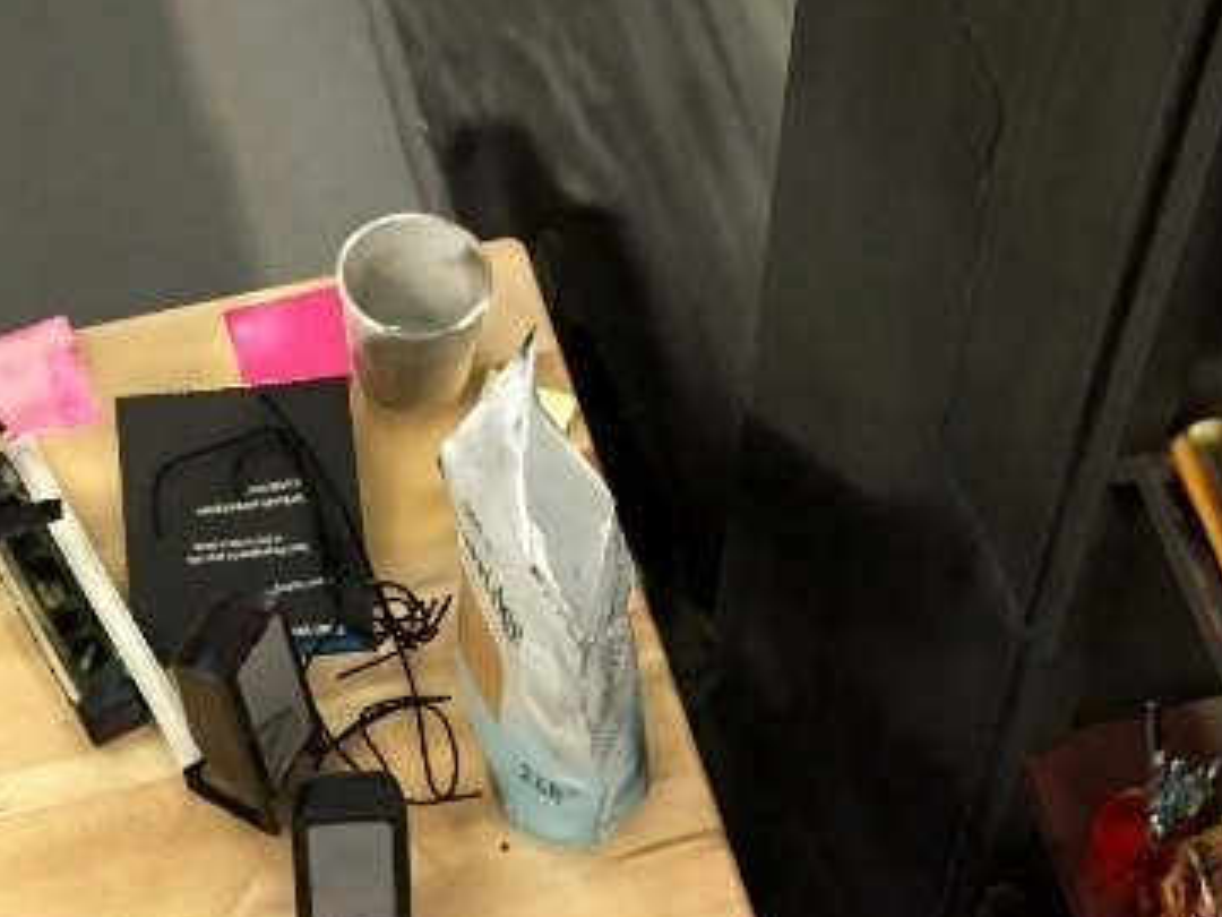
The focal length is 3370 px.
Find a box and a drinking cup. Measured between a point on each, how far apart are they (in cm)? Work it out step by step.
Box: pixel (276, 528), depth ~ 205.7 cm
Drinking cup: pixel (412, 337), depth ~ 202.6 cm
Difference across the image ~ 14.2 cm
Depth difference = 205.7 - 202.6 = 3.1 cm
Distance = sqrt(difference across the image**2 + depth difference**2) = sqrt(14.2**2 + 3.1**2) = 14.5 cm
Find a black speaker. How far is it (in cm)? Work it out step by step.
Location: (347, 820)
Edge pixels: (296, 876), (410, 872)
Size in pixels = sqrt((410 - 296)**2 + (876 - 872)**2) = 114 px
Actual size ~ 6.2 cm
Distance from the camera = focal length * actual size / size in pixels = 3370 * 6.2 / 114 = 183.3 cm
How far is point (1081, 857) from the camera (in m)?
2.222
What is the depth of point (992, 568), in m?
2.209
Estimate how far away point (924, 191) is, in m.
2.112
